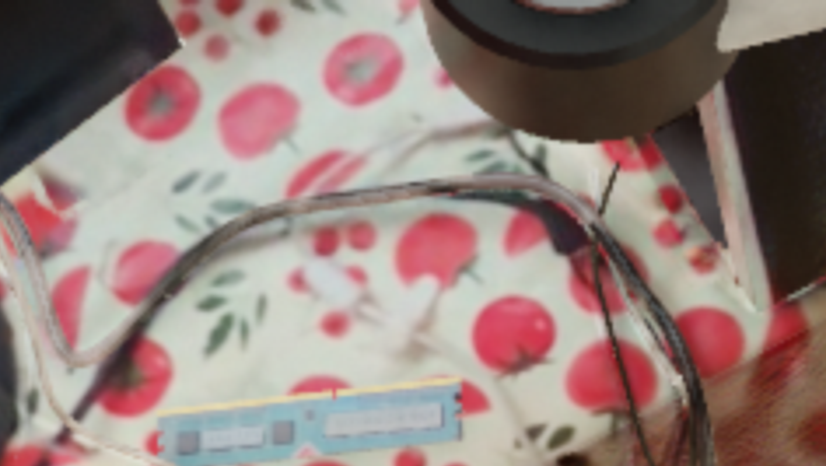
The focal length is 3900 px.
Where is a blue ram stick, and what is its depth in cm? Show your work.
Pixel: (428, 415)
Edges: (157, 442), (461, 408)
Span in the image = sqrt((461 - 157)**2 + (442 - 408)**2) = 306 px
Physical span ~ 13.3 cm
Depth = focal length * physical span / span in the image = 3900 * 13.3 / 306 = 169.5 cm
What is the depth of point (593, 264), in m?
1.67
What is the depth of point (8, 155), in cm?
151.4
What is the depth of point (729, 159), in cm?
150.6
